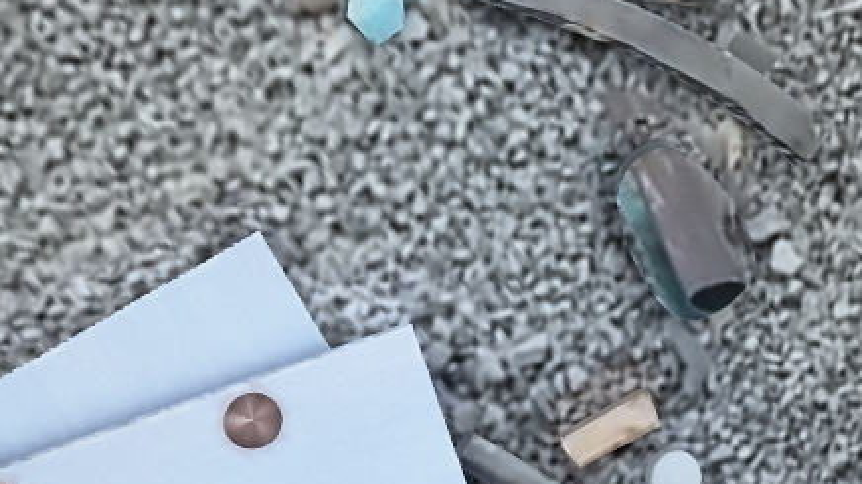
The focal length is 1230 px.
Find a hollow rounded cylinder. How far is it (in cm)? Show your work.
Pixel: (663, 226)
Opposite edges: (630, 154), (730, 303)
Apparent size = sqrt((730 - 630)^2 + (303 - 154)^2) = 179 px
True size: about 10.2 cm
Distance from the camera = focal length * true size / apparent size = 1230 * 10.2 / 179 = 70.1 cm
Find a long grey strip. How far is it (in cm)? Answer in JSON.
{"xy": [732, 93], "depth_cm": 70.8}
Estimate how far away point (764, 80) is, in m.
0.713
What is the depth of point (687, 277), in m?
0.689
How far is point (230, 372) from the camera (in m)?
0.635
